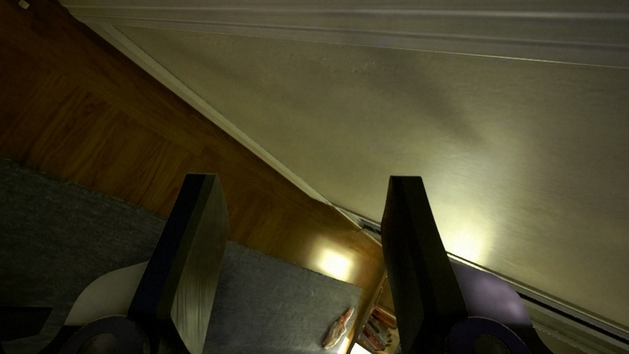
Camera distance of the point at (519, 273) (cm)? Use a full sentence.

From the viewpoint of this photo, the point at (519, 273) is 118.1 cm away.

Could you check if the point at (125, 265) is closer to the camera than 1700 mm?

Yep.

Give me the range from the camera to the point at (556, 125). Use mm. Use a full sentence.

From the viewpoint of this photo, the point at (556, 125) is 370 mm away.

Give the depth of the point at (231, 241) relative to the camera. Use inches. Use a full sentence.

The point at (231, 241) lies at roughly 59.6 in from the camera.

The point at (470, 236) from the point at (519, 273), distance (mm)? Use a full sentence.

The actual distance between the point at (470, 236) and the point at (519, 273) is close to 329 mm.

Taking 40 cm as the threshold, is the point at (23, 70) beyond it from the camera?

Yep.

